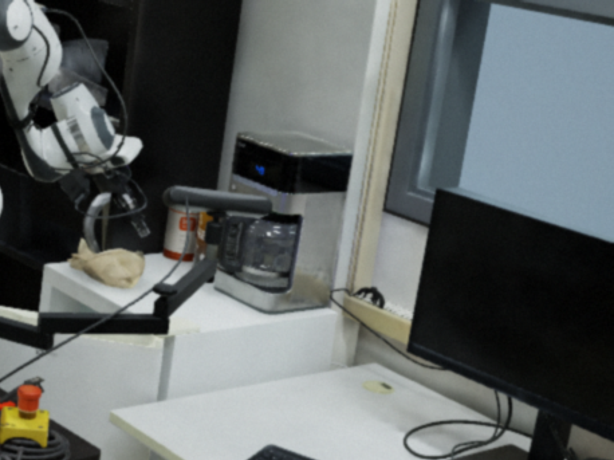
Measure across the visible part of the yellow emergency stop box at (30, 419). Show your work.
Actual span ≈ 7.8 cm
Edge pixels: (0, 418), (48, 421)
Span in the image = √((48 - 0)² + (421 - 418)²) = 48 px
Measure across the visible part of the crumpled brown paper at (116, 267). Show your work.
Actual span ≈ 16.5 cm
Edge pixels: (72, 257), (143, 273)
Span in the image = √((143 - 72)² + (273 - 257)²) = 73 px
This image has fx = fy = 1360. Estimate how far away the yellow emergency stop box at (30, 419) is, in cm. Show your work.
Distance from the camera = focal length · actual span / span in the image = 1360 · 7.8 / 48 = 221.0 cm
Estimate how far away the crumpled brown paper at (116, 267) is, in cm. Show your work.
Distance from the camera = focal length · actual span / span in the image = 1360 · 16.5 / 73 = 307.4 cm
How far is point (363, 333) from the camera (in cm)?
320.9
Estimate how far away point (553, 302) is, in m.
2.43
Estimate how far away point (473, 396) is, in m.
2.97
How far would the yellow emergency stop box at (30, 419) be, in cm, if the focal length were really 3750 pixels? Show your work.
Distance from the camera = focal length · actual span / span in the image = 3750 · 7.8 / 48 = 609.4 cm
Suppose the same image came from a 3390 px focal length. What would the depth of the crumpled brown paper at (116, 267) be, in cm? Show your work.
Distance from the camera = focal length · actual span / span in the image = 3390 · 16.5 / 73 = 766.2 cm
